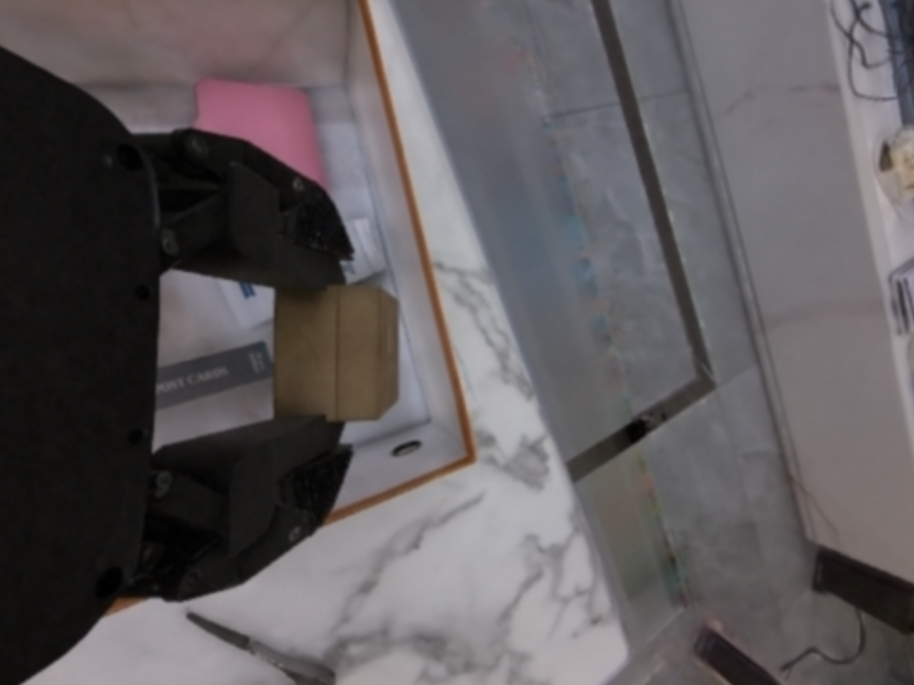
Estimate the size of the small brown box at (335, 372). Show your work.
Physical size ~ 5.7 cm
Endpoints: (335, 285), (335, 422)
Size in the image = 422 - 285 = 137 px
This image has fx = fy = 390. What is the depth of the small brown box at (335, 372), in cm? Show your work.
Distance from the camera = focal length * physical size / size in the image = 390 * 5.7 / 137 = 16.2 cm
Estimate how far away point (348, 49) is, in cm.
27.3
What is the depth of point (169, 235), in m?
0.085
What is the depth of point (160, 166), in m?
0.089
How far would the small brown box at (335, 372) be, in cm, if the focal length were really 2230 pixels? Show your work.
Distance from the camera = focal length * physical size / size in the image = 2230 * 5.7 / 137 = 92.8 cm
